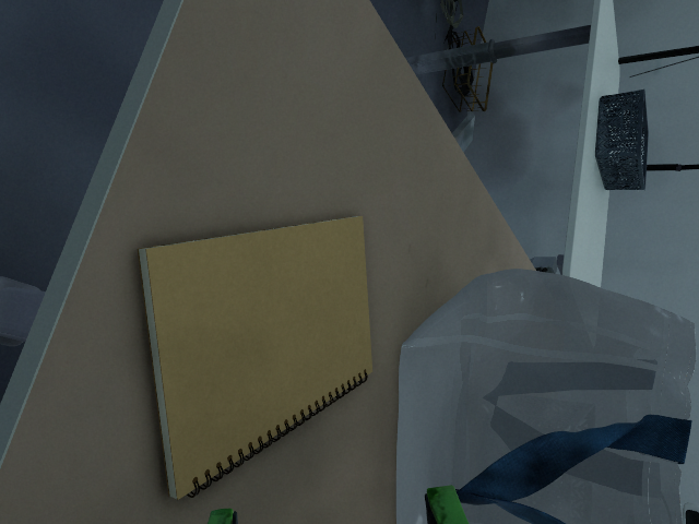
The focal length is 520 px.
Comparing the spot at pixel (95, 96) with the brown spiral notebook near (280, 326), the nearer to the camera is the brown spiral notebook near (280, 326).
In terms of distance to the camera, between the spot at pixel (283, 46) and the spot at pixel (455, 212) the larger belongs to the spot at pixel (455, 212).
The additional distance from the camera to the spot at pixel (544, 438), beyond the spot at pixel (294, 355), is 3.0 in.
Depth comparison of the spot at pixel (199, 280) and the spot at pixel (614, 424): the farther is the spot at pixel (614, 424).
